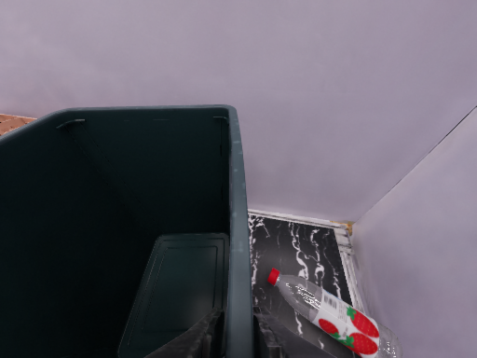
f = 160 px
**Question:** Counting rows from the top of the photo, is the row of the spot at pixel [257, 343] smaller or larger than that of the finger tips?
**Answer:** Larger.

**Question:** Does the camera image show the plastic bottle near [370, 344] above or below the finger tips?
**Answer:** Below.

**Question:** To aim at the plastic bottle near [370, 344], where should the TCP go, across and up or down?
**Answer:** 21.9 cm to the right, 24.3 cm down.

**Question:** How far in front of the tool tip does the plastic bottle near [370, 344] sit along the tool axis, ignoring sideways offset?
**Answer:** 11.9 cm.

